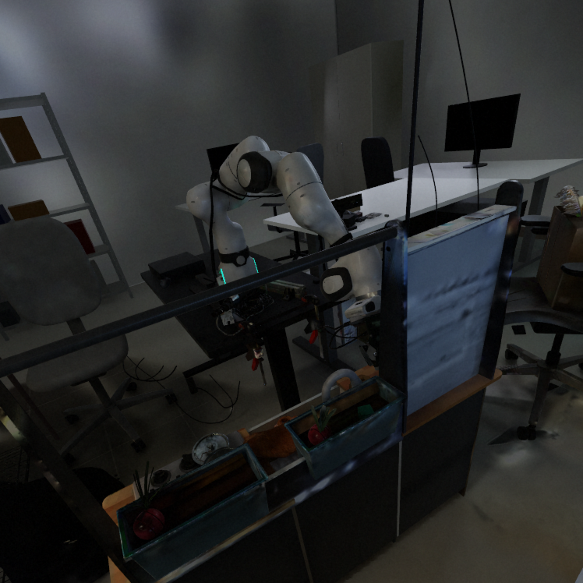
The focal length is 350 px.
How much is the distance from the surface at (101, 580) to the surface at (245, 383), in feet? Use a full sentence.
A straight line from the surface at (101, 580) to the surface at (245, 383) would be 3.9 feet long.
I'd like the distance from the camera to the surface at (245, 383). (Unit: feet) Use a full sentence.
Relative to the camera, the surface at (245, 383) sits at a depth of 6.9 feet.
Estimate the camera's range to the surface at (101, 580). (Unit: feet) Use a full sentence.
The distance from the camera to the surface at (101, 580) is 3.5 feet.
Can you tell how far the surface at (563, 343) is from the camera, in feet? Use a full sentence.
Looking through the camera, the surface at (563, 343) is about 6.6 feet away.
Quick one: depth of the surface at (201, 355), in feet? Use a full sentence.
The estimated depth of the surface at (201, 355) from the camera is 8.2 feet.
